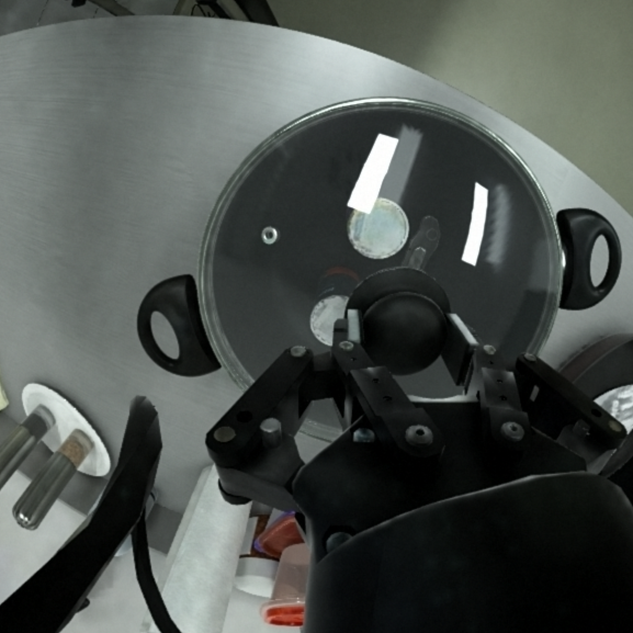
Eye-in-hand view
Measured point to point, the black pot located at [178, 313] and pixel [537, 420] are 0.22 meters apart.
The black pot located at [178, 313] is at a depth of 0.22 meters.
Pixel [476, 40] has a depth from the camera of 0.81 meters.
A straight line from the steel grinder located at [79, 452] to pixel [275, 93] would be 0.60 meters long.
